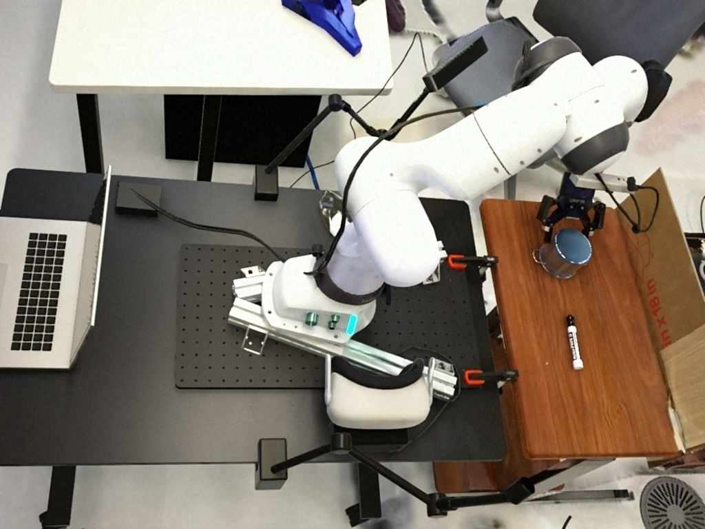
The real width of the silver metal container near (563, 255) is about 0.4 ft.
The camera depth at the headset near (386, 404) is 4.2 ft.
